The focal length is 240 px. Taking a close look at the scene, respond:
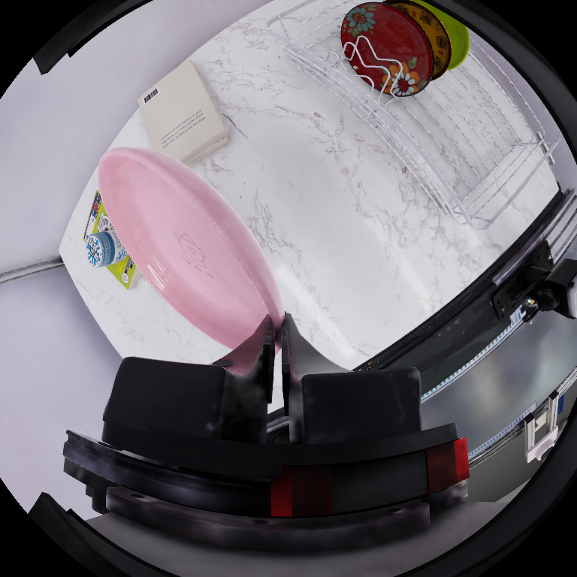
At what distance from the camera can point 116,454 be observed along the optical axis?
0.091ft

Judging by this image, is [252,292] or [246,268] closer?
[246,268]

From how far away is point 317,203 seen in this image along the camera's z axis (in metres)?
0.348

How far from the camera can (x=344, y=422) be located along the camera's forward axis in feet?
0.096

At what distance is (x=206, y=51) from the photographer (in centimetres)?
28.8

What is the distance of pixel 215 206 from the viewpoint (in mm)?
90

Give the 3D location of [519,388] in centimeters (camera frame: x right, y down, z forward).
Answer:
(58.6, 25.4, 35.9)

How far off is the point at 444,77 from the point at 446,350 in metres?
0.522

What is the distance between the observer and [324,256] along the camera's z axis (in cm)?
36.7

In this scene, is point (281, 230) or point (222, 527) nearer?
point (222, 527)

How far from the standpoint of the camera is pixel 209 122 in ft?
0.963

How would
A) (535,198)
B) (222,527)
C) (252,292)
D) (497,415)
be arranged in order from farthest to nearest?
(497,415), (535,198), (252,292), (222,527)

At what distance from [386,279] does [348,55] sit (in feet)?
1.264

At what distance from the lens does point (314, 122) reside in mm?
313

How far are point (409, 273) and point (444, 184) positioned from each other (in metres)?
0.169

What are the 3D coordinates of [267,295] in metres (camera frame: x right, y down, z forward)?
(-0.010, 0.003, 0.107)

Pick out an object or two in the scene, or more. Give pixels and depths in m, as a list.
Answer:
- pink plate (179, 236): 0.169 m
- white dish rack (451, 211): 0.245 m
- beige paperback (188, 110): 0.291 m

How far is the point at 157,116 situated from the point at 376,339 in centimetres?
56.0
